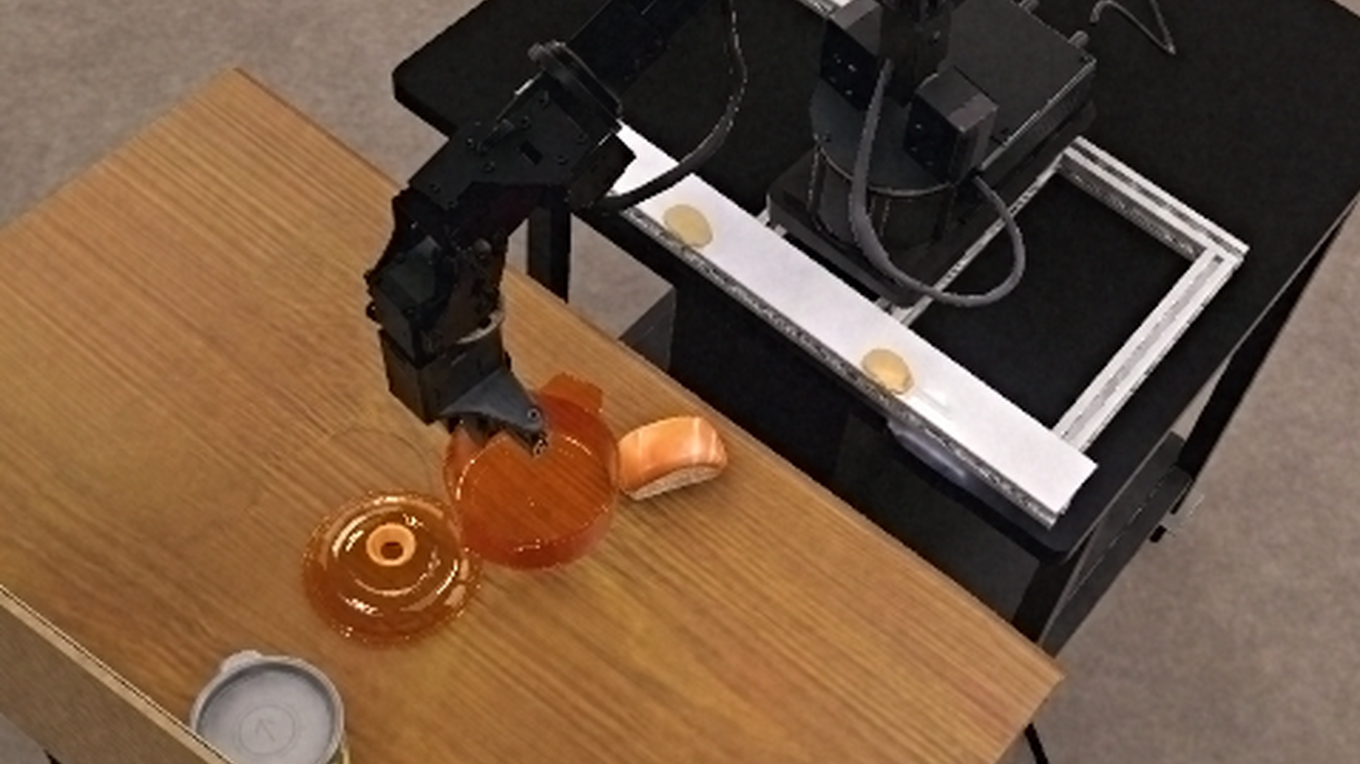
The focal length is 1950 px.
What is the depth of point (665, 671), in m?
0.98
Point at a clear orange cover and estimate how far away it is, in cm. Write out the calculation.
Location: (381, 592)
Opposite edges: (349, 501), (428, 638)
Size in pixels = √((428 − 349)² + (638 − 501)²) = 158 px
True size ≈ 8.3 cm
Distance = focal length × true size ÷ size in pixels = 1950 × 8.3 ÷ 158 = 102.4 cm
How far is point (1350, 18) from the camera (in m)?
1.38
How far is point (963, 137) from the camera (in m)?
1.04
